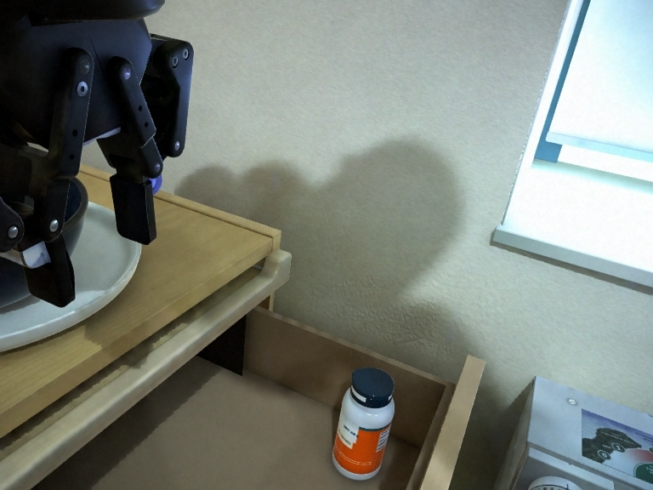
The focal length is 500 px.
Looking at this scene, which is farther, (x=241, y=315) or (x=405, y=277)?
(x=405, y=277)

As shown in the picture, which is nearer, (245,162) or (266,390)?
(266,390)

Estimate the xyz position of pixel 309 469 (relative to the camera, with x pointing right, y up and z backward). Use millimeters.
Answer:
(-16, -221, -495)

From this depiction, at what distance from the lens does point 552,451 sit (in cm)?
48.7

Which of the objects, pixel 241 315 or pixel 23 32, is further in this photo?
pixel 241 315

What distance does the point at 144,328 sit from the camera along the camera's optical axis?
0.392 m

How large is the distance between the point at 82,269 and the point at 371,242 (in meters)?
0.334

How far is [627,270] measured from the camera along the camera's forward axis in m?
0.504

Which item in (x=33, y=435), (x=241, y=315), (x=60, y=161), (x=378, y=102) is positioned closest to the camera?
(x=60, y=161)

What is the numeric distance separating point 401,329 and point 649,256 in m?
0.289

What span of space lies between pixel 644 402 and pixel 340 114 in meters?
0.470

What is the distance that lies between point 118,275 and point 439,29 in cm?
39.1

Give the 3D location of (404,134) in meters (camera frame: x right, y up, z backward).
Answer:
(0.088, 0.124, -0.566)

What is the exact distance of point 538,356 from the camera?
58.5 cm

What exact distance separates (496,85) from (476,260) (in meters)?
0.193

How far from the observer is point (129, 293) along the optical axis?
0.419m

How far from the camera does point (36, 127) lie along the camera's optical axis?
18.6 centimetres

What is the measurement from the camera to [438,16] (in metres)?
0.510

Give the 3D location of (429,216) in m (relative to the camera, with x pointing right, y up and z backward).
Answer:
(0.120, 0.033, -0.585)

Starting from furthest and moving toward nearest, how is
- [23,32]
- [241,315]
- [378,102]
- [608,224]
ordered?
[608,224] → [378,102] → [241,315] → [23,32]

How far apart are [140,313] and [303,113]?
32.4cm

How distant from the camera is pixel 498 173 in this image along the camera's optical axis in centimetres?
53.6

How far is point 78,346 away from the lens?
1.157ft
